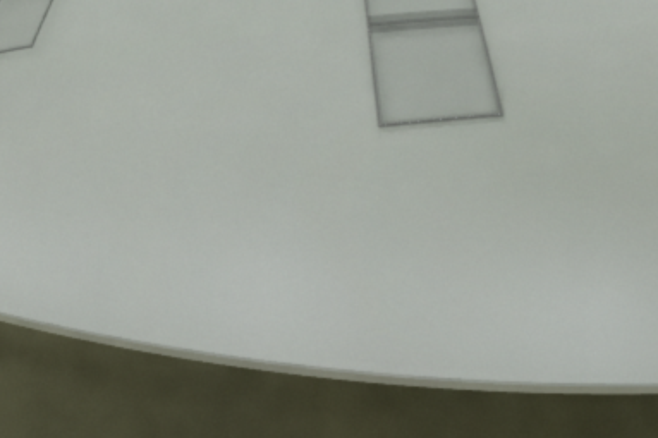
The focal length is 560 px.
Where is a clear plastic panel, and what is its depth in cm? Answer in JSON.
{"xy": [426, 19], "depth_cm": 23.5}
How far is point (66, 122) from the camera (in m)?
0.222
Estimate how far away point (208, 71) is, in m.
0.232
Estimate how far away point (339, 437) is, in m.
0.857
